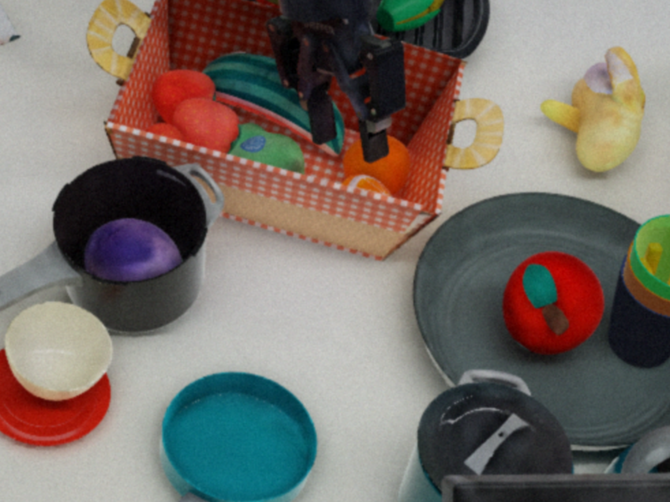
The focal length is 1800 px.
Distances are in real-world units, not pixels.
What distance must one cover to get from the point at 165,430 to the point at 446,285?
27.5 cm

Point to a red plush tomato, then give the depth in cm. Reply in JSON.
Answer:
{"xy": [547, 306], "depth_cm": 138.1}

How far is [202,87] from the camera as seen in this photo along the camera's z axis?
1.475 m

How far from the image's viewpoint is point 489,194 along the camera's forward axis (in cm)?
154.2

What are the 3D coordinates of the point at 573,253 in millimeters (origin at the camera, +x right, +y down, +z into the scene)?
(200, 2, 1508)

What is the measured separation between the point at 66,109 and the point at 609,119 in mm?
466

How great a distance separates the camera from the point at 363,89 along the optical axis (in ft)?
4.541

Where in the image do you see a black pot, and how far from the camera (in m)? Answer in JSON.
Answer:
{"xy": [113, 302], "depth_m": 1.329}

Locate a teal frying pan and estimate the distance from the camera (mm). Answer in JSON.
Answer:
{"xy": [269, 459], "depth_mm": 1327}

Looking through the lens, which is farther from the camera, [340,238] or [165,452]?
[340,238]

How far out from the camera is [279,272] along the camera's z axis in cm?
144.4

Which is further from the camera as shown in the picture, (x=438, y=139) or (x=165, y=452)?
(x=438, y=139)

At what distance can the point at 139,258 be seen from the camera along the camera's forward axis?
1325 millimetres

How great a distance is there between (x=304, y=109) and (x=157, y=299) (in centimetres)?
22.1

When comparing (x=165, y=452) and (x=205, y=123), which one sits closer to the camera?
(x=165, y=452)

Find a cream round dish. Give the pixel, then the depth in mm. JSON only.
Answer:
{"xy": [63, 360], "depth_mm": 1342}

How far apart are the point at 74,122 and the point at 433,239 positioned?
320 millimetres

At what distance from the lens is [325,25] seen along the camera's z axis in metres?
1.378

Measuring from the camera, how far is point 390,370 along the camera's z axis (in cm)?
140.2

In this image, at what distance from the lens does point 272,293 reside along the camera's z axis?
56.25 inches

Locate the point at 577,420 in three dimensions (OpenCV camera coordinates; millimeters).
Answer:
(189, 132, 1397)
